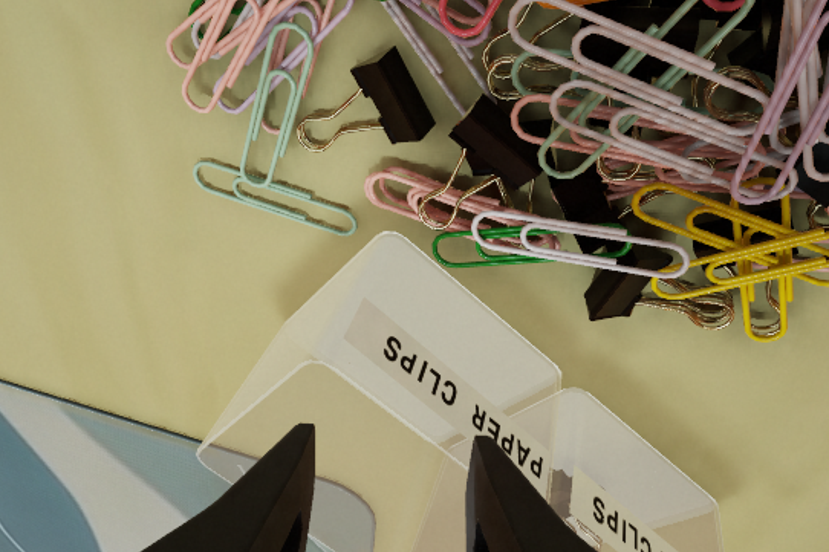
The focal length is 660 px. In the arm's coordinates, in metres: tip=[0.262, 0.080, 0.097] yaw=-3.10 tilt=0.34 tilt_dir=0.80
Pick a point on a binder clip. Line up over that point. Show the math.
Binder clip: pixel (377, 80)
Going straight down, the gripper lands at: (474, 239)
Error right in the image ≈ -0.028 m
Error up in the image ≈ 0.035 m
Image right, in the arm's axes = (cos(yaw), sin(yaw)) = (cos(-3.10), sin(-3.10)) = (-0.999, -0.042)
Image up, in the arm's axes = (-sin(yaw), cos(yaw)) = (0.042, -0.999)
Move = error right · image right + error up · image up = -0.028 · (-0.999, -0.042) + 0.035 · (0.042, -0.999) = (0.029, -0.034) m
Target = tip + move = (0.262, 0.080) + (0.029, -0.034) = (0.291, 0.046) m
Distance to move = √(0.029² + (-0.034)²) = 0.045 m
Already lined up (within 0.02 m)? 0.045 ≥ 0.02, so no
